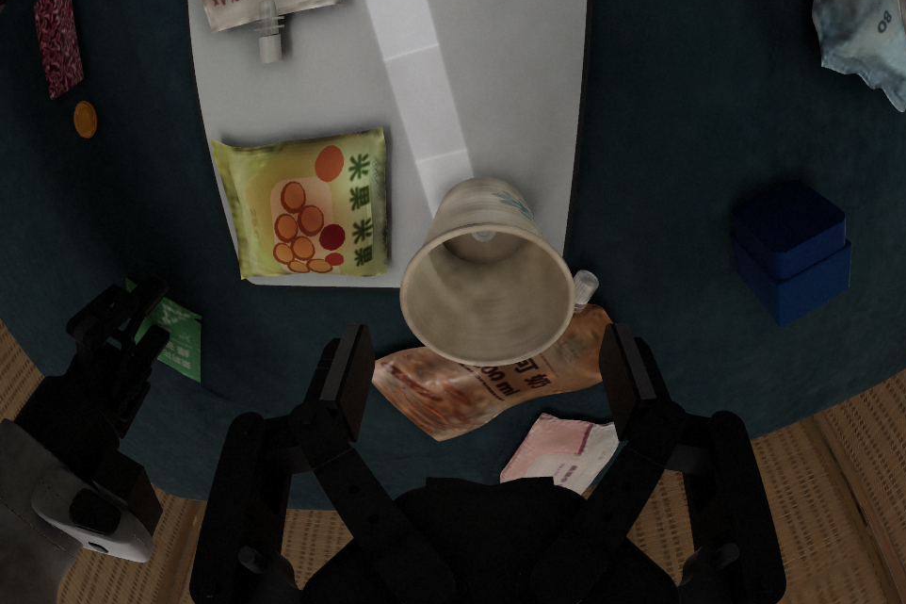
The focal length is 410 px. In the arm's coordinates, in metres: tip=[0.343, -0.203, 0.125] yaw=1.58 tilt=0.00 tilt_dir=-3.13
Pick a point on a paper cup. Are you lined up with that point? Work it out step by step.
Paper cup: pixel (509, 296)
Spot straight below the gripper: (485, 231)
Error right in the picture ~ 0.013 m
Error up in the picture ~ -0.030 m
Picture right, in the arm's axes = (cos(yaw), sin(yaw)) = (cos(1.58), sin(1.58)) = (-0.009, 1.000)
Picture up, in the arm's axes = (-sin(yaw), cos(yaw)) = (-1.000, -0.009)
Move = error right * picture right + error up * picture up = 0.013 * (-0.009, 1.000) + (-0.030) * (-1.000, -0.009) = (0.030, 0.013) m
Goal = tip + move = (0.343, -0.203) + (0.030, 0.013) = (0.373, -0.190) m
Distance to move = sqrt(0.030**2 + 0.013**2) = 0.033 m
Lined up (within 0.02 m)? 0.033 >= 0.02, so no
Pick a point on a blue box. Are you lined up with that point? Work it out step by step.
Blue box: pixel (811, 251)
Spot straight below the gripper: (485, 231)
Error right in the picture ~ 0.186 m
Error up in the picture ~ 0.011 m, ignoring height (the point only appears below the landing spot because of the viewpoint)
Picture right, in the arm's axes = (cos(yaw), sin(yaw)) = (cos(1.58), sin(1.58)) = (-0.009, 1.000)
Picture up, in the arm's axes = (-sin(yaw), cos(yaw)) = (-1.000, -0.009)
Move = error right * picture right + error up * picture up = 0.186 * (-0.009, 1.000) + 0.011 * (-1.000, -0.009) = (-0.013, 0.186) m
Goal = tip + move = (0.343, -0.203) + (-0.013, 0.186) = (0.330, -0.017) m
Distance to move = sqrt((-0.013)**2 + 0.186**2) = 0.186 m
Lined up (within 0.02 m)? 0.186 >= 0.02, so no
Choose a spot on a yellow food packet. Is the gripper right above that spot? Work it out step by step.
Yellow food packet: pixel (283, 210)
Spot straight below the gripper: (485, 231)
Error right in the picture ~ -0.111 m
Error up in the picture ~ 0.018 m
Picture right, in the arm's axes = (cos(yaw), sin(yaw)) = (cos(1.58), sin(1.58)) = (-0.009, 1.000)
Picture up, in the arm's axes = (-sin(yaw), cos(yaw)) = (-1.000, -0.009)
Move = error right * picture right + error up * picture up = -0.111 * (-0.009, 1.000) + 0.018 * (-1.000, -0.009) = (-0.017, -0.111) m
Goal = tip + move = (0.343, -0.203) + (-0.017, -0.111) = (0.326, -0.314) m
Distance to move = sqrt((-0.017)**2 + (-0.111)**2) = 0.112 m
Lined up (within 0.02 m)? 0.112 >= 0.02, so no
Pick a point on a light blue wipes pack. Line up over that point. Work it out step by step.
Light blue wipes pack: pixel (874, 31)
Spot straight below the gripper: (485, 231)
Error right in the picture ~ 0.214 m
Error up in the picture ~ 0.144 m
Picture right, in the arm's axes = (cos(yaw), sin(yaw)) = (cos(1.58), sin(1.58)) = (-0.009, 1.000)
Picture up, in the arm's axes = (-sin(yaw), cos(yaw)) = (-1.000, -0.009)
Move = error right * picture right + error up * picture up = 0.214 * (-0.009, 1.000) + 0.144 * (-1.000, -0.009) = (-0.146, 0.213) m
Goal = tip + move = (0.343, -0.203) + (-0.146, 0.213) = (0.197, 0.010) m
Distance to move = sqrt((-0.146)**2 + 0.213**2) = 0.258 m
Lined up already (within 0.02 m)? 0.258 >= 0.02, so no
